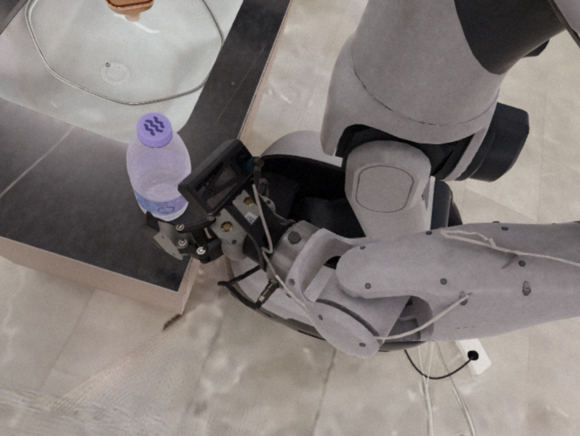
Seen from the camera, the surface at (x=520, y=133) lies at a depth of 603 millimetres.
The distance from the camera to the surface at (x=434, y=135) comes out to 522 millimetres.
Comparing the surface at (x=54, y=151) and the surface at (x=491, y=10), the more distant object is the surface at (x=54, y=151).
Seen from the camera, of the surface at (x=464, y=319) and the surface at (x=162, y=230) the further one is the surface at (x=162, y=230).
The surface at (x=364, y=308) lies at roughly 333 millimetres from the camera.
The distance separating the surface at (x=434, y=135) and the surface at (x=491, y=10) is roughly 190 millimetres.
